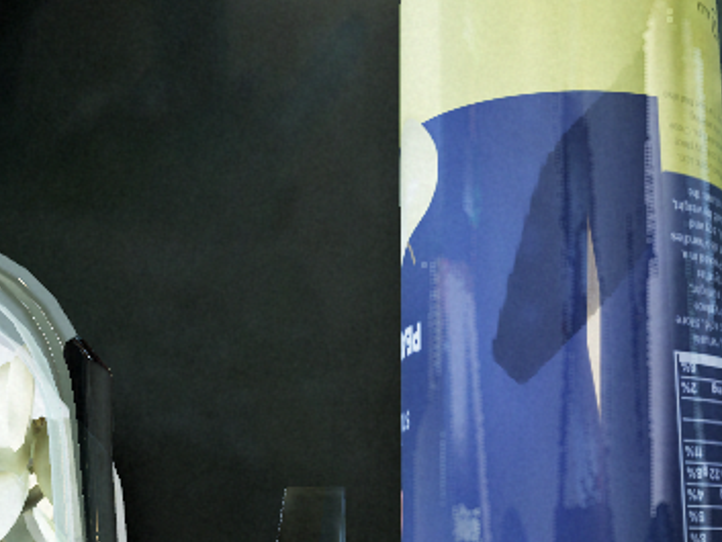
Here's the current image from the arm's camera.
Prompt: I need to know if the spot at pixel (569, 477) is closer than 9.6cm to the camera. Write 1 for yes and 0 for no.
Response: 0

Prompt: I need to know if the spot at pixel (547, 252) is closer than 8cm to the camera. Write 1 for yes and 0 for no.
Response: 0

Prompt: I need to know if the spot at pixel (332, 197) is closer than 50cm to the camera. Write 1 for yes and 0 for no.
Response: 1

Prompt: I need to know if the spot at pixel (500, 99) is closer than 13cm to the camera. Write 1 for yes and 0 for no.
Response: 0

